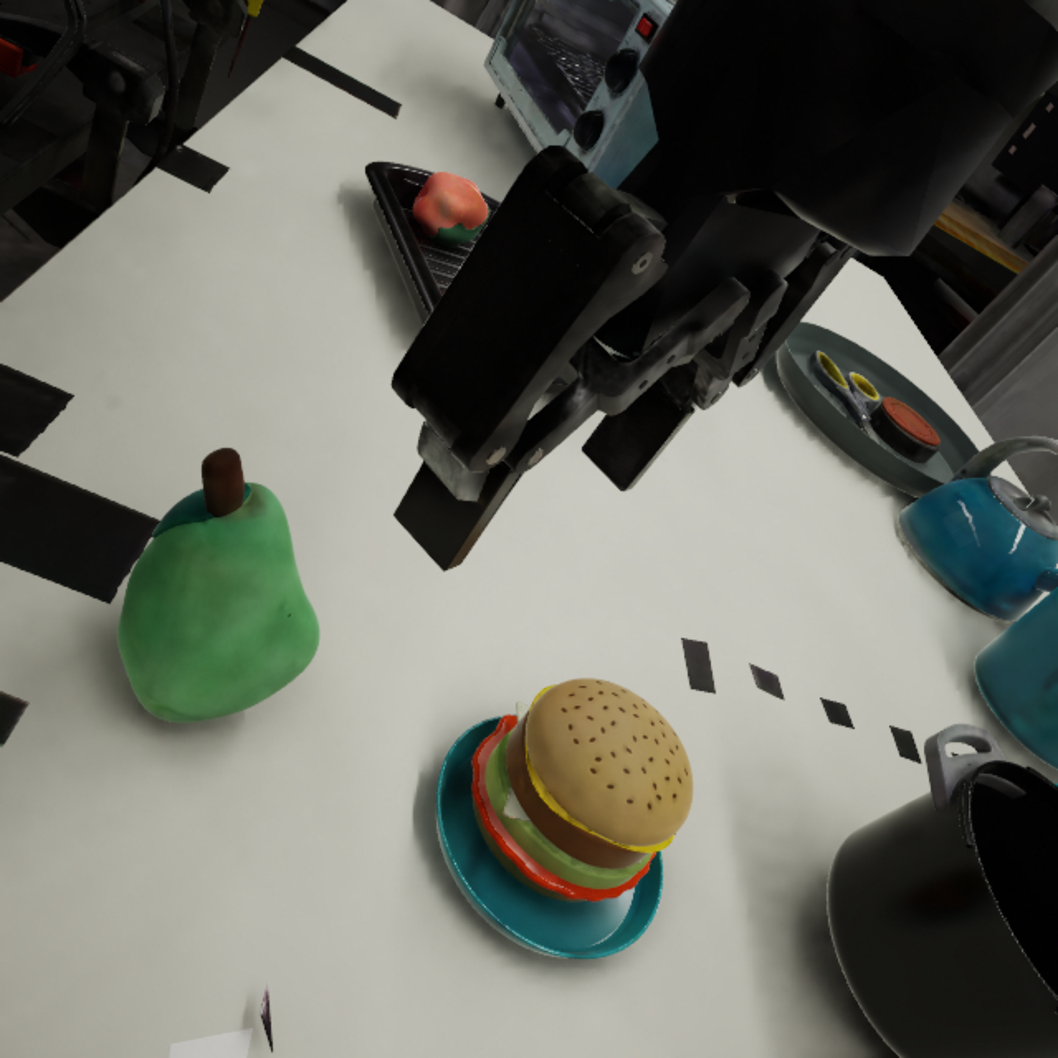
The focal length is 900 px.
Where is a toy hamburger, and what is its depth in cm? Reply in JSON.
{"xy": [620, 777], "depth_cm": 30.8}
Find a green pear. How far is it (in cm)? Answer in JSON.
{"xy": [230, 617], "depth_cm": 28.5}
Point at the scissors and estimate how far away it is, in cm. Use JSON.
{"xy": [855, 387], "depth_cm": 93.3}
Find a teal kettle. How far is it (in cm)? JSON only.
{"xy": [944, 529], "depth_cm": 71.7}
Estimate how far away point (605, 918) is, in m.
0.339
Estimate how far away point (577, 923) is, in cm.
33.1
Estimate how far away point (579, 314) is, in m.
0.162
